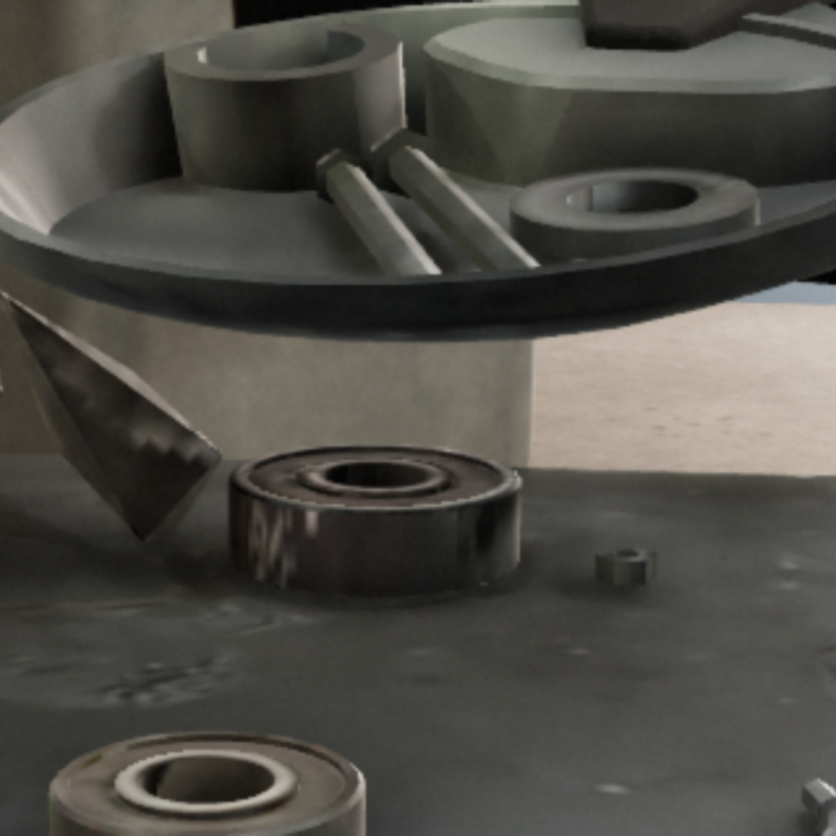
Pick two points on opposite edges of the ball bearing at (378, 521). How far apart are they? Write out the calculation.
Actual span ~ 4.6 cm
Edge pixels: (227, 521), (519, 521)
Apparent span = 519 - 227 = 292 px
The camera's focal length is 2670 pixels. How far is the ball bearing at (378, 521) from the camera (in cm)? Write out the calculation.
Depth = focal length * actual span / apparent span = 2670 * 4.6 / 292 = 42.1 cm
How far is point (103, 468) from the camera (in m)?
0.41
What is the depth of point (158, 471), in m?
0.41
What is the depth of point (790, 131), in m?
0.36
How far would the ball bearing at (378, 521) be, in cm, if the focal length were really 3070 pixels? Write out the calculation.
Depth = focal length * actual span / apparent span = 3070 * 4.6 / 292 = 48.4 cm
